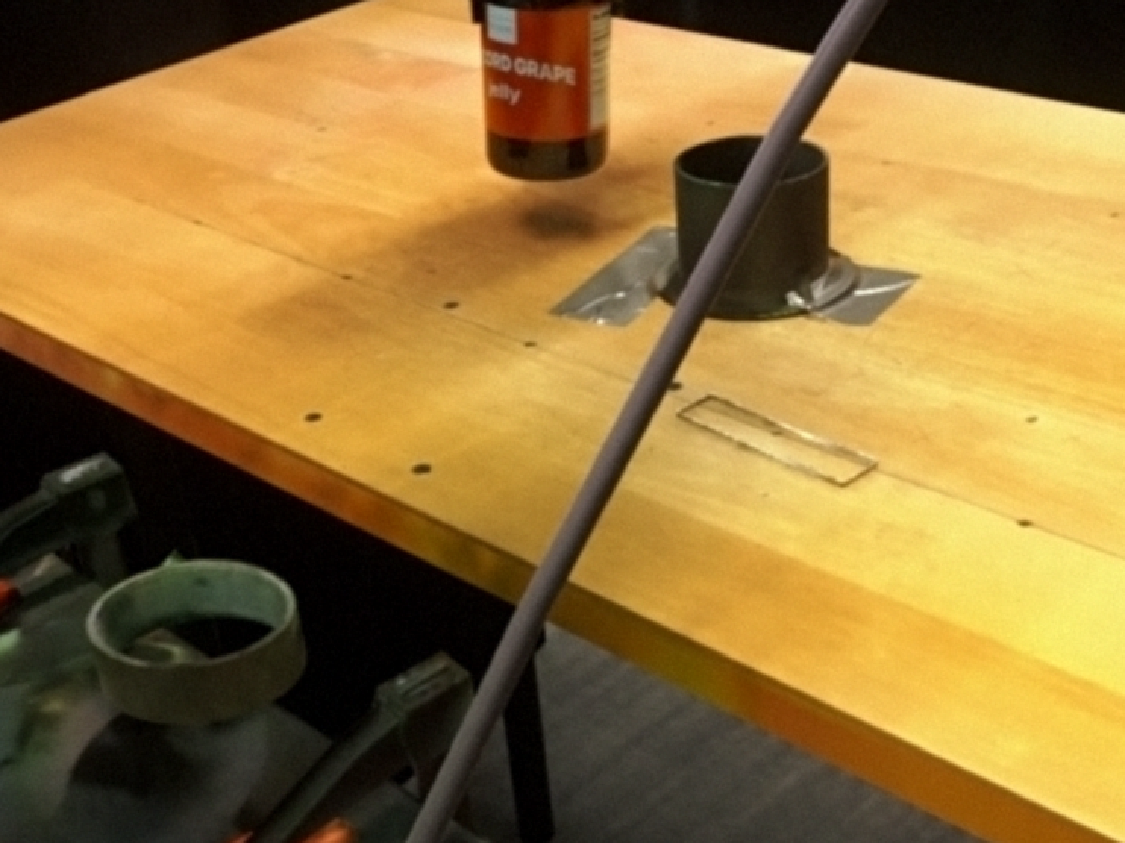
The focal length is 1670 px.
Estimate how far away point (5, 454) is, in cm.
136.0
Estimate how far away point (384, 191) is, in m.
1.049
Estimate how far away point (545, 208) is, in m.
1.005
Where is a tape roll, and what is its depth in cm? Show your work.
Location: (199, 695)
Edge pixels: (94, 661), (296, 611)
Size in the image = √((296 − 94)² + (661 − 611)²) = 208 px
True size ≈ 8.0 cm
Depth = focal length × true size / size in the image = 1670 × 8.0 / 208 = 64.2 cm
